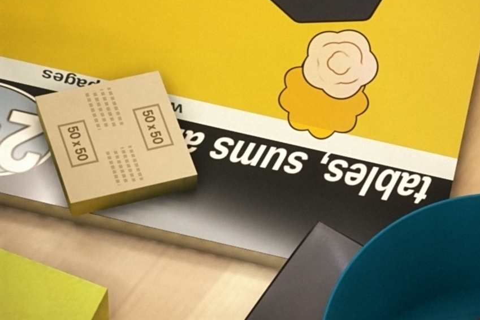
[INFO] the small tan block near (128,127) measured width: 5 centimetres
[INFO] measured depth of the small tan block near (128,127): 71 centimetres
